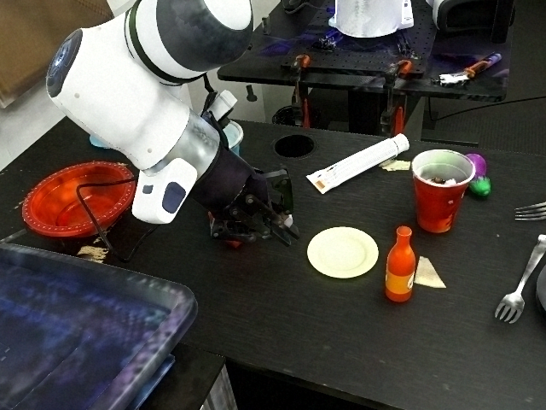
camera depth of the white tube located at (386,154):
855 mm
the orange bottle located at (405,260) depth estimate:
612 mm
how much farther the pale yellow saucer located at (331,244) is than the point at (141,157):
208 mm
more remote of the silver fork located at (540,245) and the bar clamp located at (298,111):
The bar clamp
the red cup located at (428,212) depth estimate:
718 mm
depth of the point at (269,178):
620 mm
distance from camera to the point at (198,318):
667 mm
